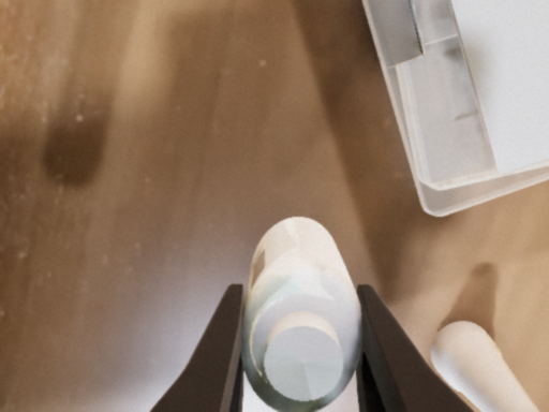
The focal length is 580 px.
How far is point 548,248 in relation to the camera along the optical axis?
21.9 centimetres

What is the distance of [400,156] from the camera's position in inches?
8.37

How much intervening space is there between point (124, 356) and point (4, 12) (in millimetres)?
133

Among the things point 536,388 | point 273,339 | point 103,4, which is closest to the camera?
point 273,339

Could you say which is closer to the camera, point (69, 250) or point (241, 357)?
point (241, 357)

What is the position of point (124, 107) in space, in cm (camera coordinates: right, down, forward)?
(-5.4, -3.5, 20.8)

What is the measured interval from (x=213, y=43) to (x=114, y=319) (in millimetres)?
109

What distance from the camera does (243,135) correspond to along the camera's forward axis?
0.210 metres

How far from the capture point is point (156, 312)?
8.66 inches

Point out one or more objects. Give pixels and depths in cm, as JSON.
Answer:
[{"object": "white glue bottle", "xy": [294, 325], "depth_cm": 11.3}]

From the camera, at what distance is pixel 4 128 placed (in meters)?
0.208

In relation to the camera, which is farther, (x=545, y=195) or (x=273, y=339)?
(x=545, y=195)

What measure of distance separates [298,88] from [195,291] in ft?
0.278

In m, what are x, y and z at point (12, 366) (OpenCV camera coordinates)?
(-0.101, 0.062, 0.222)

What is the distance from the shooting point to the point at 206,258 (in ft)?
0.712

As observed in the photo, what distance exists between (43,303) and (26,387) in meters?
0.035

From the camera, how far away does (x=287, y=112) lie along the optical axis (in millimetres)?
209

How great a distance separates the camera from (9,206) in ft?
0.697
